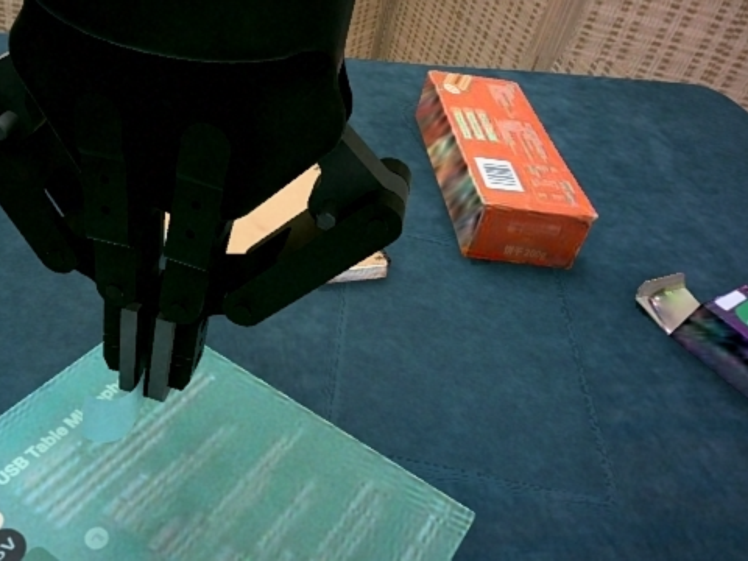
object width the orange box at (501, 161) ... 3.9 inches
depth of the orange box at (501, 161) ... 24.4 inches
